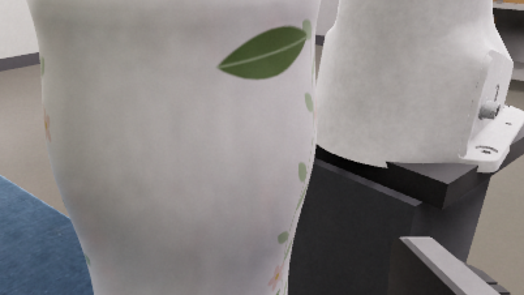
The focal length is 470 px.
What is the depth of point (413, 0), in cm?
31.9
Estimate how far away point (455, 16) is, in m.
0.32
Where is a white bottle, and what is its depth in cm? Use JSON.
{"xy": [140, 55], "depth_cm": 7.5}
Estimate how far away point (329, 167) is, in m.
0.40
